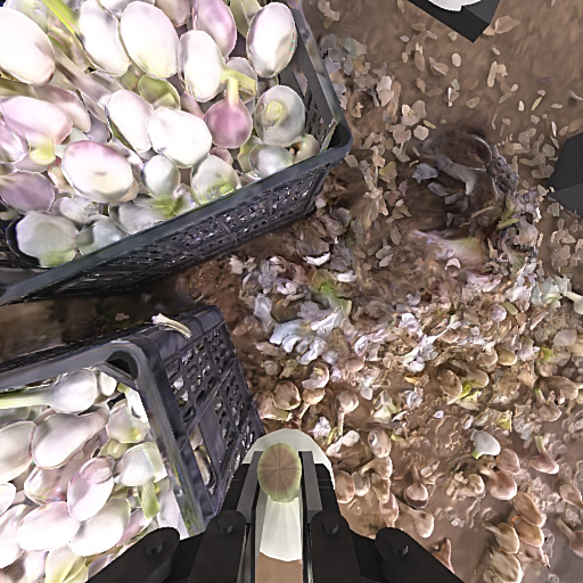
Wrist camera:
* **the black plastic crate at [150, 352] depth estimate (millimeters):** 199
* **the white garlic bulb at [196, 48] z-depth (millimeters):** 230
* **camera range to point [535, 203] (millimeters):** 402
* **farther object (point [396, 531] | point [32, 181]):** point [32, 181]
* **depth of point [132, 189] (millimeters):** 278
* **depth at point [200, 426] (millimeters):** 250
